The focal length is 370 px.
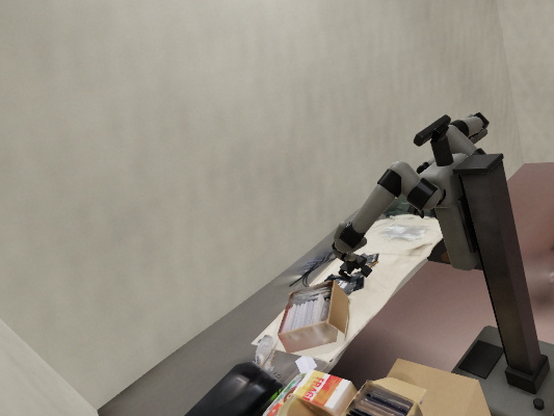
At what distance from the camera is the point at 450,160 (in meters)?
1.194

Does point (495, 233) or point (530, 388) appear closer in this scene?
point (495, 233)

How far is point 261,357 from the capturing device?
5.033 feet

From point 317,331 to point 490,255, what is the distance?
70.2 cm

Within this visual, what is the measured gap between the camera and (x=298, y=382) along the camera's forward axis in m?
1.252

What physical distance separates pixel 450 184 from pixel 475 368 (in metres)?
0.977

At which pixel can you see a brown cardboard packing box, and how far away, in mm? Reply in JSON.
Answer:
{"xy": [311, 336], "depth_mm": 1422}

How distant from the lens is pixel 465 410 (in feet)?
3.854

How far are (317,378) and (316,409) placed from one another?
0.103m

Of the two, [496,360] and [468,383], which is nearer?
[468,383]

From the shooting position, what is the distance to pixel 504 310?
125.5 cm

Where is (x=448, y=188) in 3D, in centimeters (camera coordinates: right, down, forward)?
(56.5, -7.0, 117.6)

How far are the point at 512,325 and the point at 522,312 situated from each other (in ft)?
0.225

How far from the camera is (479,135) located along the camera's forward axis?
1464 millimetres

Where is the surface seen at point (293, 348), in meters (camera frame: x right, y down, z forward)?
(0.059, 0.558, 1.467)

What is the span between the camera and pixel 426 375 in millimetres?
1388

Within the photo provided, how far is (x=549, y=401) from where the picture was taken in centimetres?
125.7

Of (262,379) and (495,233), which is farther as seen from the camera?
(262,379)
